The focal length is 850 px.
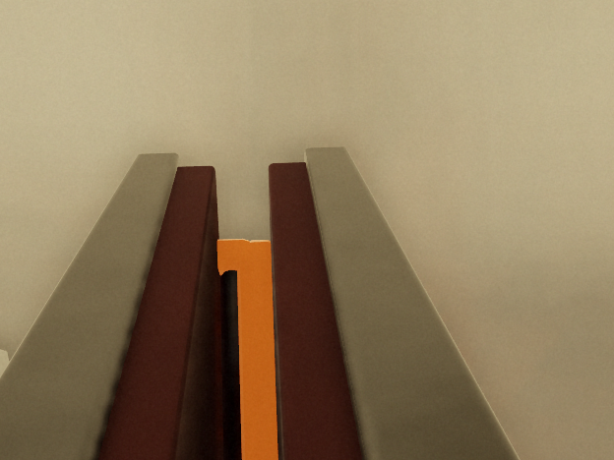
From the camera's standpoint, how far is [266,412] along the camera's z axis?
0.07m

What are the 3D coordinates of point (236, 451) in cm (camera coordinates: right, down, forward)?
(-0.5, 1.7, 6.5)

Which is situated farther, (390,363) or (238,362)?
(238,362)

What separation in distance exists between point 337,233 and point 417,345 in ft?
0.05

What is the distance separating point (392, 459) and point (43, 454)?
1.3 cm

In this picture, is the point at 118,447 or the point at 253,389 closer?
the point at 118,447

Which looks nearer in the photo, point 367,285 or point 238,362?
point 367,285

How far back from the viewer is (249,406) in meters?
0.07

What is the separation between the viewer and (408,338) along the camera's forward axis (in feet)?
0.13

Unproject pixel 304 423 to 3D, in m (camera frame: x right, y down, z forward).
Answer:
(0.000, 0.008, 0.035)

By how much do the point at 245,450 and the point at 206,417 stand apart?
0.01 meters

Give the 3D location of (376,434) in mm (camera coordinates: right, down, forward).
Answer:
(3, 8, 33)

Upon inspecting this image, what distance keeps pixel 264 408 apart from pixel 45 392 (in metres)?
0.03

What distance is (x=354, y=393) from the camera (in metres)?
0.04

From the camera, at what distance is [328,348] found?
1.61 inches

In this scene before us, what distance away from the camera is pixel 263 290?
0.219ft

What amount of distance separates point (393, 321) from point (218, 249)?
0.03 m

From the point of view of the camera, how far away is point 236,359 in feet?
0.22

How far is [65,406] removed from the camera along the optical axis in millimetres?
35

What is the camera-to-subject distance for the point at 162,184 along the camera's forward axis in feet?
0.20
